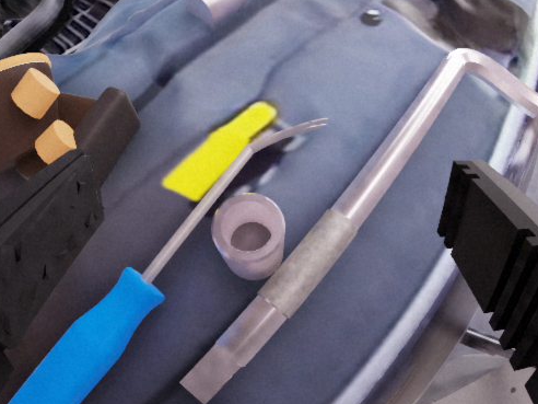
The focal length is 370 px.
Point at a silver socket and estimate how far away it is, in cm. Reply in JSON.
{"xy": [234, 235], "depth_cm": 14.1}
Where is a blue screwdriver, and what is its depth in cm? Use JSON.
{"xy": [60, 385], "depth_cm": 10.5}
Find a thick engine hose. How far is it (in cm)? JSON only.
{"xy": [18, 45], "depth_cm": 29.5}
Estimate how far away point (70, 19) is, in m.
0.345
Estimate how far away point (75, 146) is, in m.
0.129
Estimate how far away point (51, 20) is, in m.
0.321
